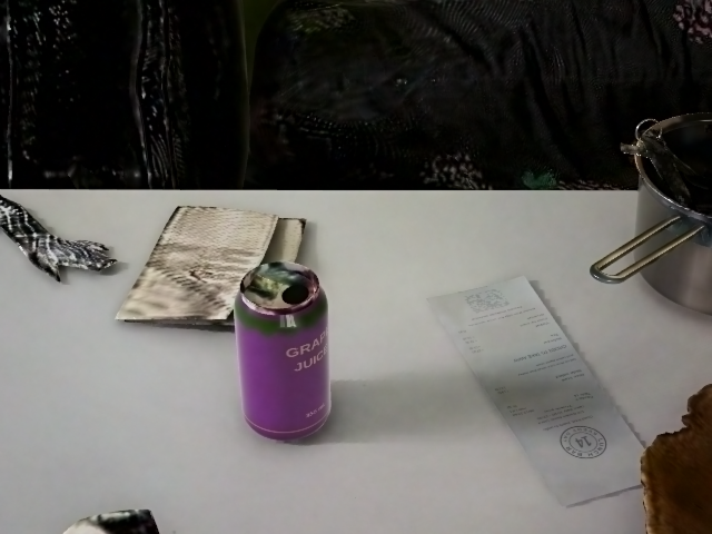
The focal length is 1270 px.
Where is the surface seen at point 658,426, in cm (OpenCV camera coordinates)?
(22.3, 11.8, 93.4)

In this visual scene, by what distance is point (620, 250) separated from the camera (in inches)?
36.27

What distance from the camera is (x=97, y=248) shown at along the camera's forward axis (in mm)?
1114

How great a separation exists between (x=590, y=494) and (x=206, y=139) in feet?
2.055

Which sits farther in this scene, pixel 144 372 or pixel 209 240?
pixel 209 240

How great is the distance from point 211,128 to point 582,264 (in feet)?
1.463

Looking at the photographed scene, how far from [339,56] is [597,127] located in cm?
32.9

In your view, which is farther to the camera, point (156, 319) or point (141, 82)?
point (141, 82)

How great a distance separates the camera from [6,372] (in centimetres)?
99.0

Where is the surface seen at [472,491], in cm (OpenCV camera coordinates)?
(8.1, 15.6, 88.4)

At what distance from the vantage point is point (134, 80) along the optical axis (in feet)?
4.353

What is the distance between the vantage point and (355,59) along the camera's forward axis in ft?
5.058

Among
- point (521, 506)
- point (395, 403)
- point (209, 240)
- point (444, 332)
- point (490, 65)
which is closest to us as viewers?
point (521, 506)

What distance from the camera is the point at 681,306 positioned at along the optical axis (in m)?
1.048

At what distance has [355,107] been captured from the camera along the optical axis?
5.049 ft

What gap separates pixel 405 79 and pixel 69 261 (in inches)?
22.73

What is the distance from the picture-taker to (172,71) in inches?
52.69
